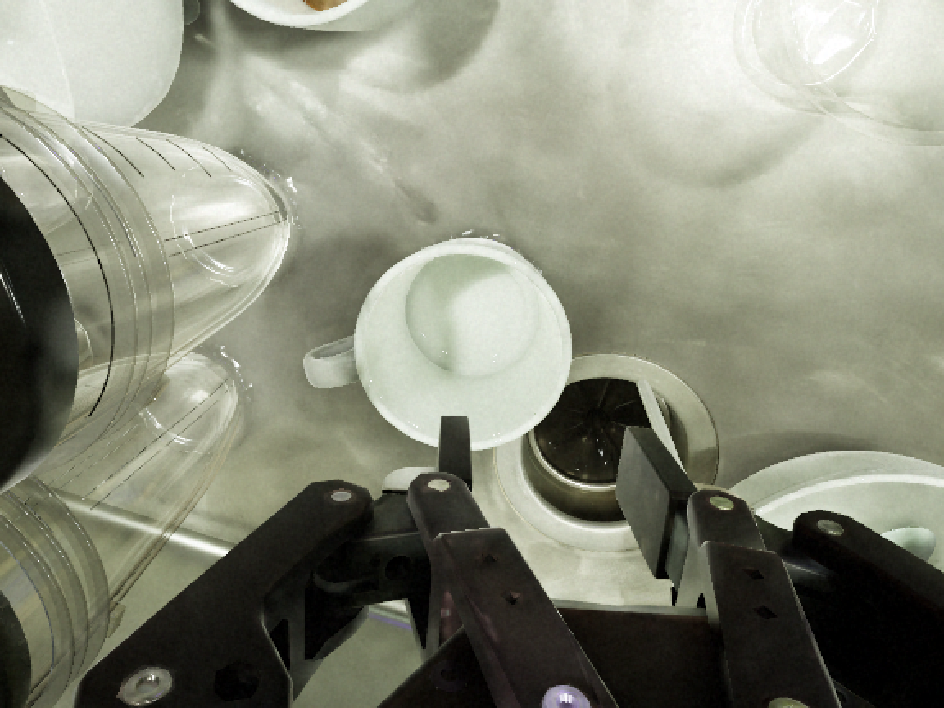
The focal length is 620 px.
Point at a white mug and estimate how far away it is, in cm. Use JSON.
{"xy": [515, 330], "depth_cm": 25.0}
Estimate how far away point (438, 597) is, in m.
0.10
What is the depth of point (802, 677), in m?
0.07
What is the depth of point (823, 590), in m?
0.11
